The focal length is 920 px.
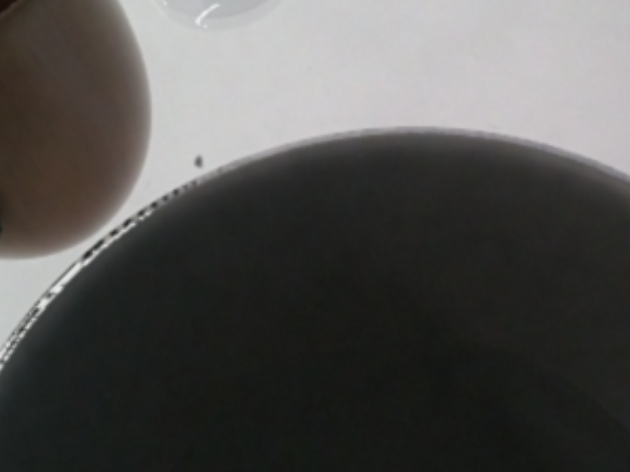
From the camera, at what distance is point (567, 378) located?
12.8 cm

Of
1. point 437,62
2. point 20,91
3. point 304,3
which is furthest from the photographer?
point 304,3

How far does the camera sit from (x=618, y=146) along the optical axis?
35.6cm

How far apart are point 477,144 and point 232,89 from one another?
0.984 ft

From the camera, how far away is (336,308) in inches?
4.98

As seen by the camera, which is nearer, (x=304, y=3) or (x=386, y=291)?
(x=386, y=291)

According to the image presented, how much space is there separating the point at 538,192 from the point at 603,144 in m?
0.272

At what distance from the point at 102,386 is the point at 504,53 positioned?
1.035 ft

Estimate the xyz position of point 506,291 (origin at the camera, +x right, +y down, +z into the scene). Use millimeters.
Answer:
(25, 7, 120)

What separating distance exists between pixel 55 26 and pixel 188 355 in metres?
0.104

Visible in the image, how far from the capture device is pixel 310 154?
0.335 ft

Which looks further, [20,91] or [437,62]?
[437,62]

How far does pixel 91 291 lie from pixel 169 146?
28.6 centimetres

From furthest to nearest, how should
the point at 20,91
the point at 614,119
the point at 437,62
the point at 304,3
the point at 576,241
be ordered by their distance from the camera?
the point at 304,3, the point at 437,62, the point at 614,119, the point at 20,91, the point at 576,241

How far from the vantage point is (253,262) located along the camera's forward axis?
112 mm

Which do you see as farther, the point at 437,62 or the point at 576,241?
the point at 437,62

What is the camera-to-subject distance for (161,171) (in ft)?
1.220

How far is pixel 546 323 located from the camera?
12.1 cm

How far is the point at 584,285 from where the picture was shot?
0.110 meters

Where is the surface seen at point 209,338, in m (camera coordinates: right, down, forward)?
(-0.013, 0.013, 0.118)

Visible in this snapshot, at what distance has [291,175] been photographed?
0.339 ft

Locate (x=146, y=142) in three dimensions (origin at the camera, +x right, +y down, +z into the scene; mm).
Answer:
(-42, -23, 240)
